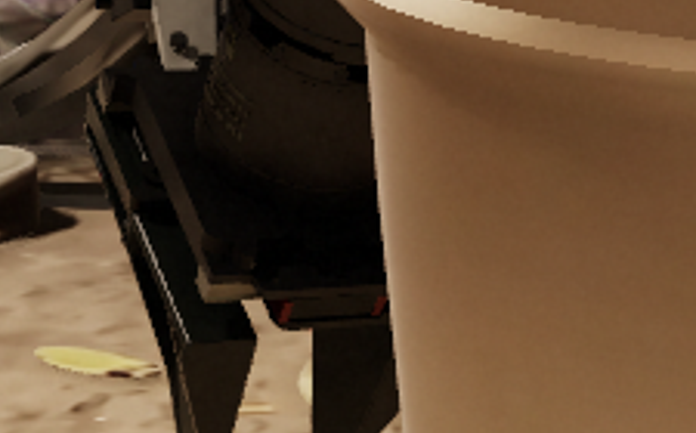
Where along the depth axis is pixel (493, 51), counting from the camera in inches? about 16.1 inches
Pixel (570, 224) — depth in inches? about 16.3 inches
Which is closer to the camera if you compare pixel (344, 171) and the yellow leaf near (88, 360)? pixel (344, 171)
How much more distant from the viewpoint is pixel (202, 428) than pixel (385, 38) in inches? about 11.1 inches
